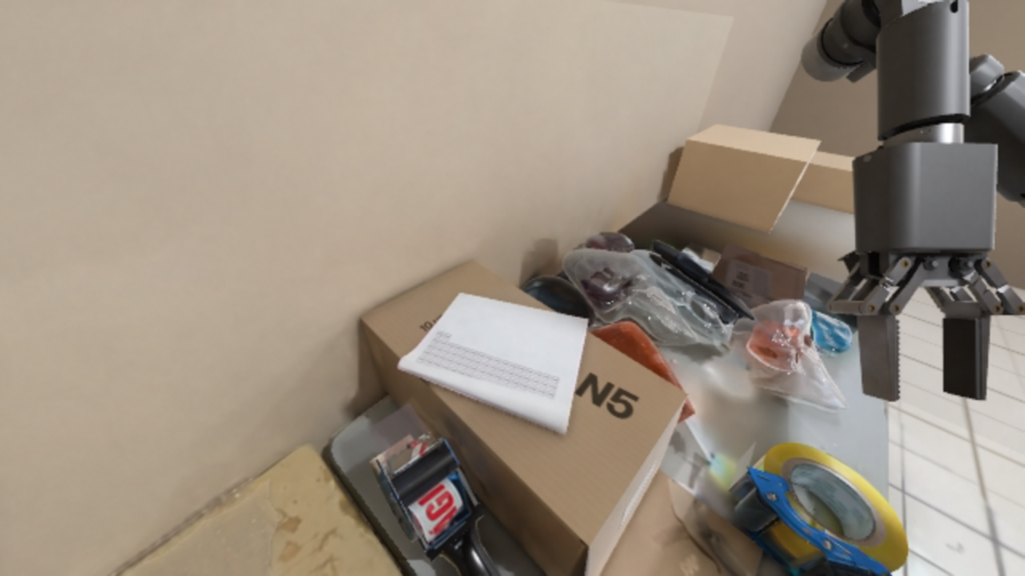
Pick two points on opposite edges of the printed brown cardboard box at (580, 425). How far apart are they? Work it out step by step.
Actual span ≈ 24.7 cm
Opposite edges: (487, 507), (646, 368)
Span in pixels = √((646 − 487)² + (507 − 368)²) = 211 px
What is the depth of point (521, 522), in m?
0.351
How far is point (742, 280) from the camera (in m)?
0.686
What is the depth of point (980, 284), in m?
0.262
